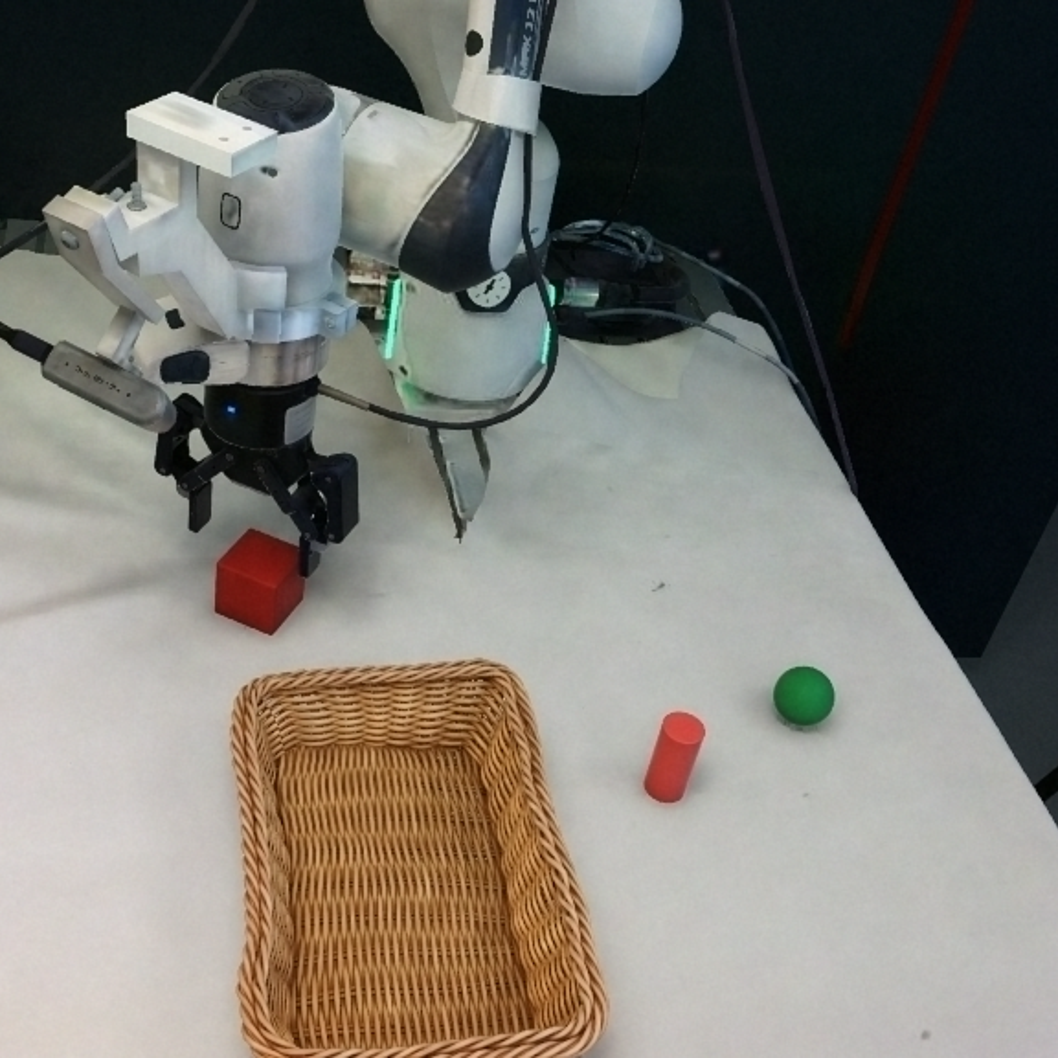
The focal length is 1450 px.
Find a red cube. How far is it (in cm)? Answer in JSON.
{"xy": [267, 575], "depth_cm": 104.4}
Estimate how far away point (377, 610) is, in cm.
110.4
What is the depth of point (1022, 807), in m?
1.027
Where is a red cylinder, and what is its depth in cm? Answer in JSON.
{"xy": [665, 779], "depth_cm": 97.4}
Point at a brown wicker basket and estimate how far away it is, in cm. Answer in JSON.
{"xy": [423, 922], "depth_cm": 87.0}
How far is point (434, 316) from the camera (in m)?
1.278
